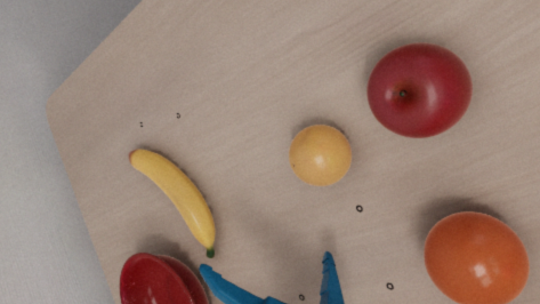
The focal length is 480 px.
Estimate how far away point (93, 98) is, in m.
0.78
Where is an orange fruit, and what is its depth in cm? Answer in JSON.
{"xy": [466, 258], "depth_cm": 35.3}
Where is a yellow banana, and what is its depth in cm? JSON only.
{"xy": [156, 173], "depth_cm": 63.7}
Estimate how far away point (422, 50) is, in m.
0.36
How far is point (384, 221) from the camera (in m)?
0.47
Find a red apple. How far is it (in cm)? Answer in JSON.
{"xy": [405, 104], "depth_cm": 36.6}
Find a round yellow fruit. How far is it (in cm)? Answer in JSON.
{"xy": [325, 157], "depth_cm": 44.0}
